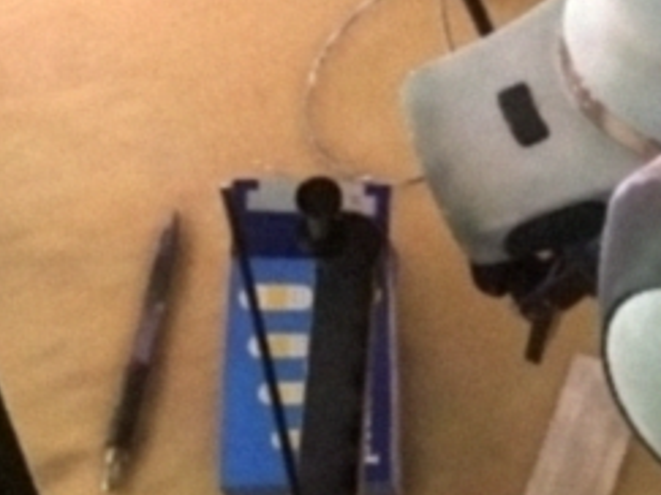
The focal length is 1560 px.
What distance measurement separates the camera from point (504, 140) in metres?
0.46

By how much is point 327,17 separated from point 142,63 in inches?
3.78

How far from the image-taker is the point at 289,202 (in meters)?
0.70

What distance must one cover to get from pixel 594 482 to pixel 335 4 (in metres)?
0.29

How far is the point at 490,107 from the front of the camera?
461mm

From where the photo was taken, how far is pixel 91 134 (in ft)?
2.58

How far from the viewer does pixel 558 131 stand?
1.479ft

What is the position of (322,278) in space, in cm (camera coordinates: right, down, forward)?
(-0.3, 1.1, 55.3)

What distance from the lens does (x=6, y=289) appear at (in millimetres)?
750

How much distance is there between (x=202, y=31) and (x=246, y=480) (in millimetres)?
262

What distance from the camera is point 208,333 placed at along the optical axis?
73.1 centimetres

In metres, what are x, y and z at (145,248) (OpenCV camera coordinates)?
(-0.086, 0.001, 0.755)

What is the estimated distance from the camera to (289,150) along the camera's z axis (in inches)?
30.47
